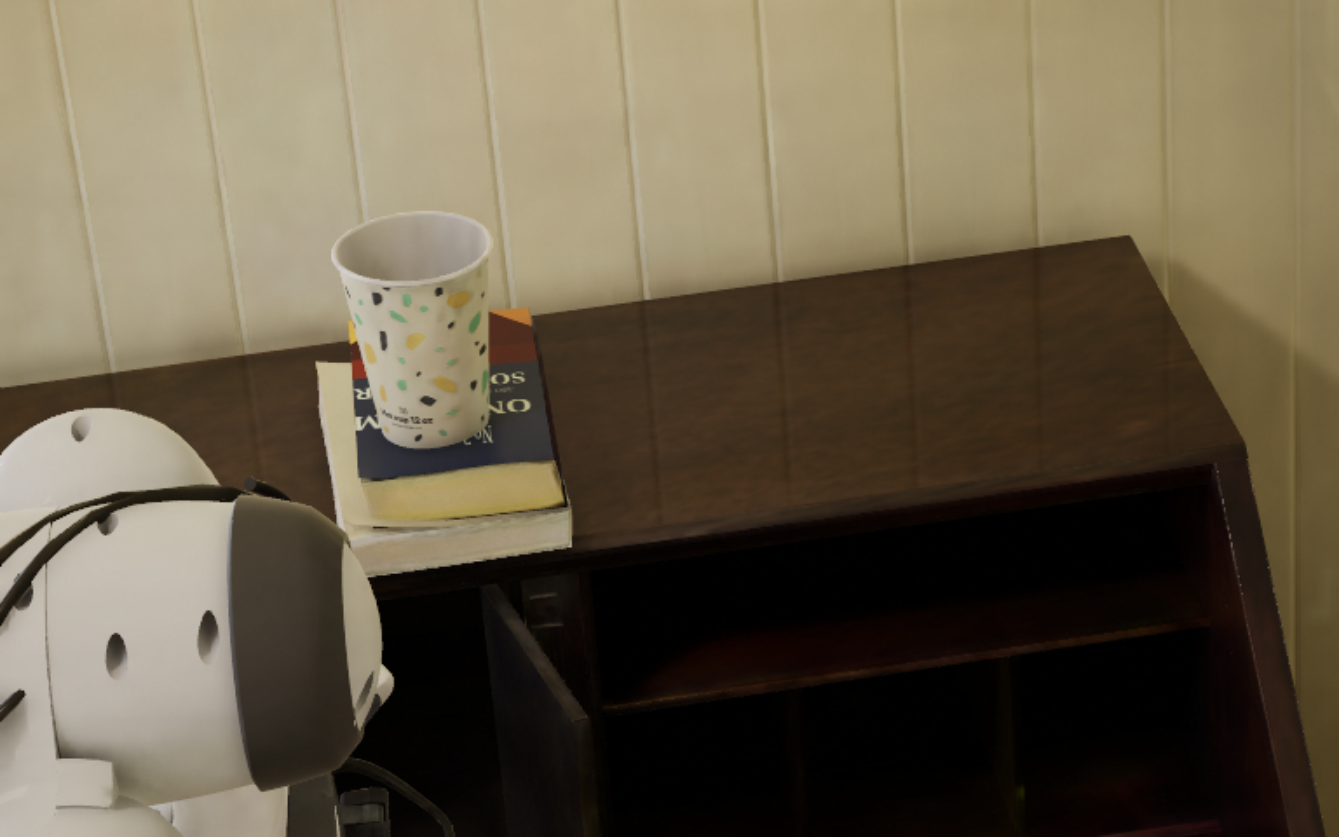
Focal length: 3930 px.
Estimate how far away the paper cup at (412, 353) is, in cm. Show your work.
Real size ≈ 13.1 cm
Opposite edges: (412, 211), (412, 448)
Apparent size = 448 − 211 = 237 px
Depth = focal length × real size ÷ apparent size = 3930 × 13.1 ÷ 237 = 217.2 cm
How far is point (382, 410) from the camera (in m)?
2.162
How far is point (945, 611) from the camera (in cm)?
230.0
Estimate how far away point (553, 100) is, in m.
2.369
